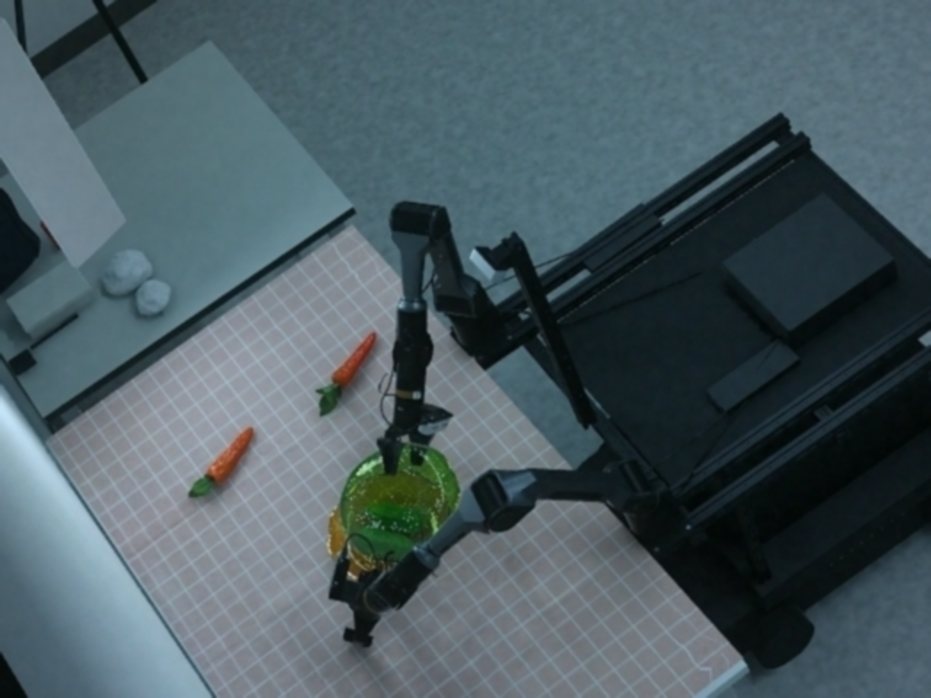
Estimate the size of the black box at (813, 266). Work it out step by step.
Actual size ≈ 27.0 cm
Opposite edges: (753, 309), (866, 230)
Size in pixels = √((866 − 753)² + (309 − 230)²) = 138 px
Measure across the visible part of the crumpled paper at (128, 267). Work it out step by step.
Actual size ≈ 11.1 cm
Opposite edges: (104, 286), (145, 256)
Size in pixels = √((145 − 104)² + (286 − 256)²) = 51 px
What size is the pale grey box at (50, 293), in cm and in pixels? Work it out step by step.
Actual size ≈ 17.0 cm
Opposite edges: (16, 317), (81, 273)
Size in pixels = √((81 − 16)² + (317 − 273)²) = 78 px
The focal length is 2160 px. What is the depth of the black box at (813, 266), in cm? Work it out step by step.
Distance = focal length × actual size / size in pixels = 2160 × 27.0 / 138 = 422.6 cm
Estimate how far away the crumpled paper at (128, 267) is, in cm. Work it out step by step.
Distance = focal length × actual size / size in pixels = 2160 × 11.1 / 51 = 470.1 cm
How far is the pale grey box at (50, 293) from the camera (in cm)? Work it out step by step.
Distance = focal length × actual size / size in pixels = 2160 × 17.0 / 78 = 470.8 cm
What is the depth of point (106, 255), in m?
4.822
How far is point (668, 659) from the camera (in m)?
3.870
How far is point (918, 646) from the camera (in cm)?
457.1
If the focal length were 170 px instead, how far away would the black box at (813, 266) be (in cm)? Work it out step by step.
Distance = focal length × actual size / size in pixels = 170 × 27.0 / 138 = 33.3 cm
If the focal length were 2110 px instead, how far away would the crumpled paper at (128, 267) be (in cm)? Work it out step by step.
Distance = focal length × actual size / size in pixels = 2110 × 11.1 / 51 = 459.2 cm
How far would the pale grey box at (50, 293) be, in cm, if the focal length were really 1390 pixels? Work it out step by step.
Distance = focal length × actual size / size in pixels = 1390 × 17.0 / 78 = 302.9 cm
